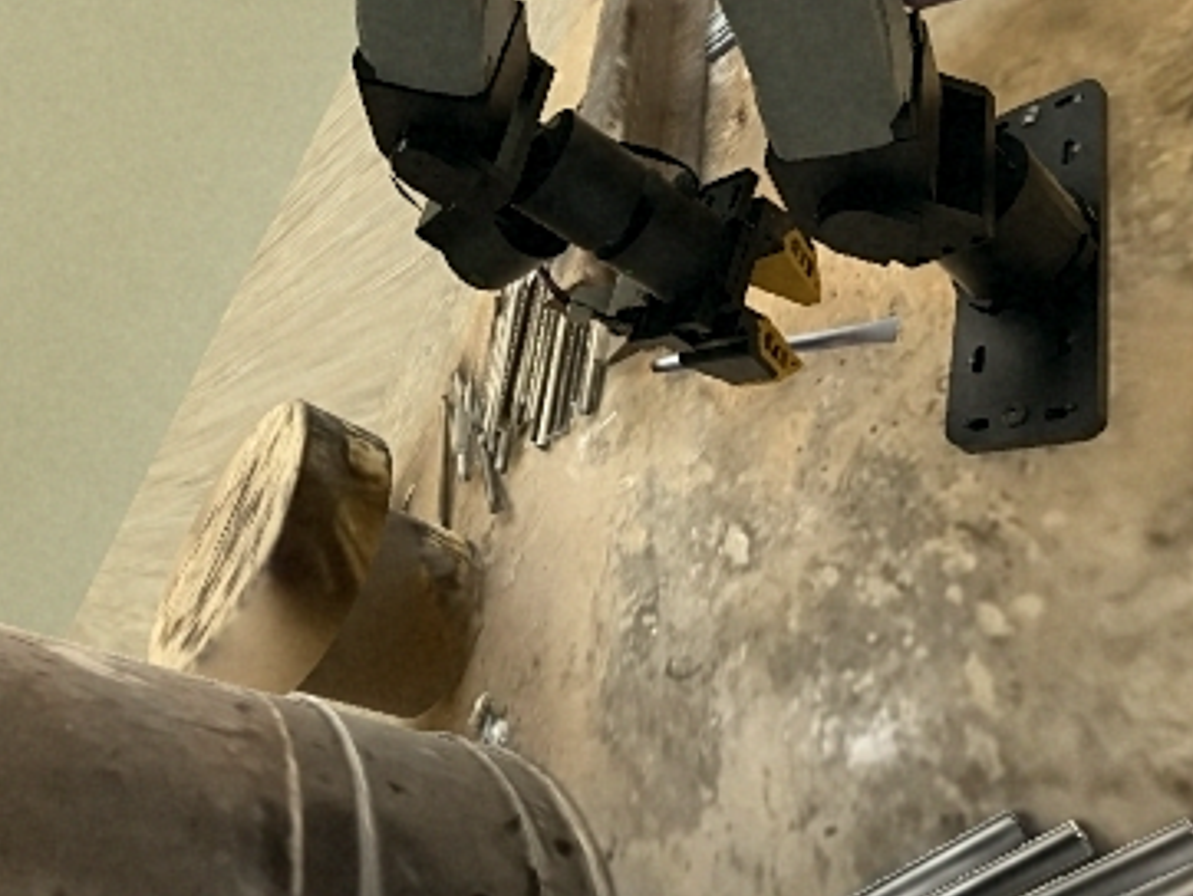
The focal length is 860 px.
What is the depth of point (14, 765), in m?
0.323
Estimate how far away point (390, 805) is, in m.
0.420
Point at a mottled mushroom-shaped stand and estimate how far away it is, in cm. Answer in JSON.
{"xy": [387, 601], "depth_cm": 63.4}
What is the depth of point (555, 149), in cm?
41.9
